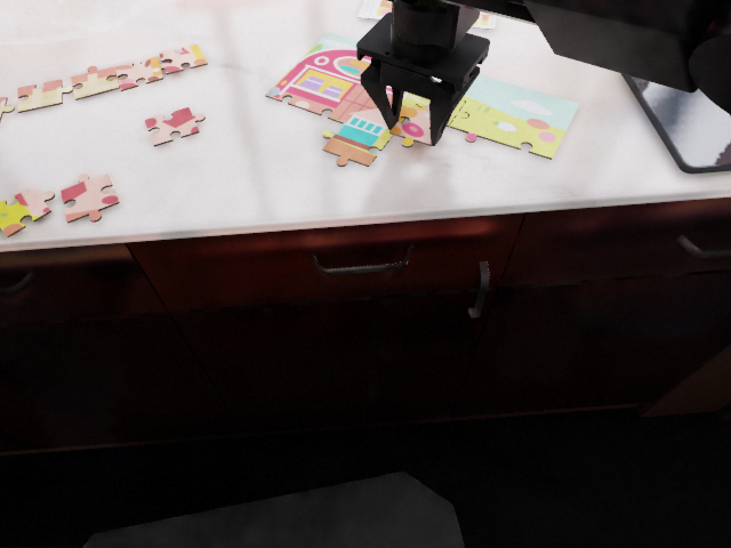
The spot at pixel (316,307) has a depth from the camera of 669 millimeters.
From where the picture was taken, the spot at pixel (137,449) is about 1104 millimeters away.
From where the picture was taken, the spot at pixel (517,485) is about 1066 millimeters away.
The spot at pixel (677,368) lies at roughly 939 millimeters from the camera.
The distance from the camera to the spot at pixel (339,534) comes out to 787 millimeters.
